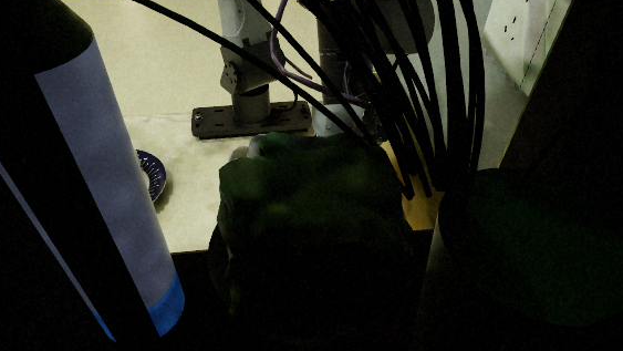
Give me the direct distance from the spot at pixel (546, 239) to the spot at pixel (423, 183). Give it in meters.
approximately 0.063m

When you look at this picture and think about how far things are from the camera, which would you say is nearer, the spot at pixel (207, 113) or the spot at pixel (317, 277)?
the spot at pixel (317, 277)

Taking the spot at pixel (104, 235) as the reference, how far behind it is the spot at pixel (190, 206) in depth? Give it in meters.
approximately 0.399m

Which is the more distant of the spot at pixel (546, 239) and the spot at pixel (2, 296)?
the spot at pixel (2, 296)

